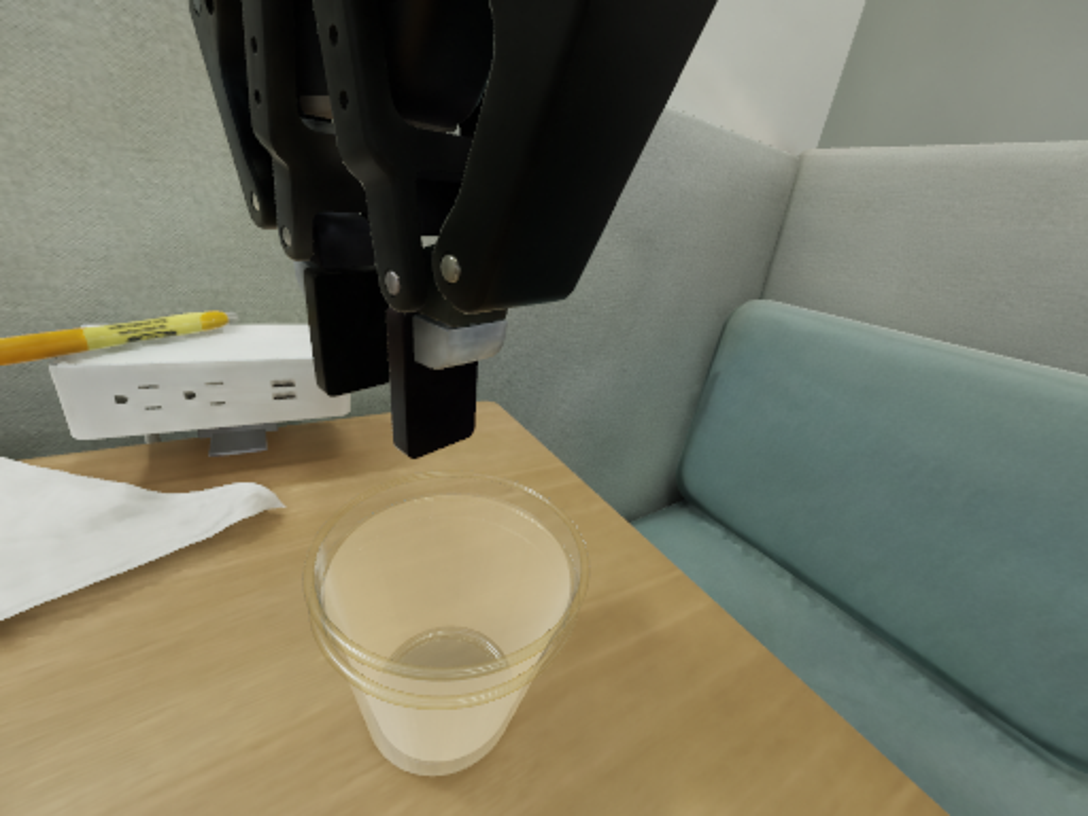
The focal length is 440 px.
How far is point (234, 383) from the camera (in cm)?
26.1
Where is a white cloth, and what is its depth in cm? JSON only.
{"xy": [113, 519], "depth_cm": 23.9}
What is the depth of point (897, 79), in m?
0.913
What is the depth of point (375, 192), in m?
0.083
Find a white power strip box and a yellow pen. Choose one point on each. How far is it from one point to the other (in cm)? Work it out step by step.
White power strip box: at (217, 381), depth ≈ 25.7 cm
Yellow pen: at (15, 349), depth ≈ 20.9 cm
Offset in the image plane ≈ 6.1 cm
Depth offset = 25.7 − 20.9 = 4.8 cm
Distance = √(offset in the image plane² + depth offset²) = √(6.1² + 4.8²) = 7.8 cm
